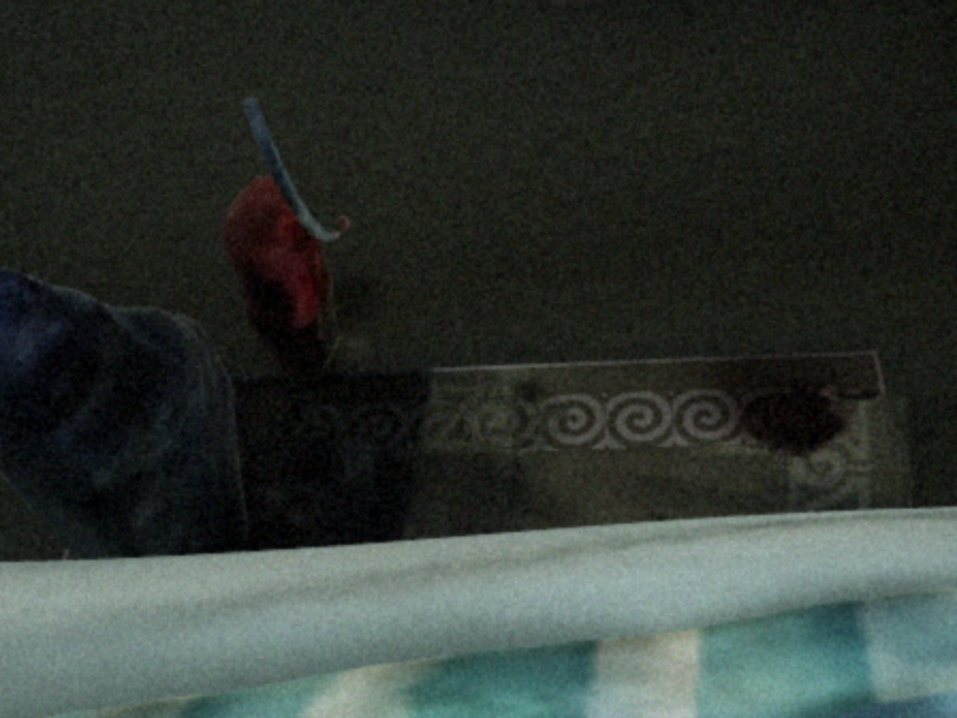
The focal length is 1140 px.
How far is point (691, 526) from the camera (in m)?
0.317
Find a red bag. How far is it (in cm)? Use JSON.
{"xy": [274, 212], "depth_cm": 153.8}
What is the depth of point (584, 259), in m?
1.858
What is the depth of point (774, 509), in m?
1.523
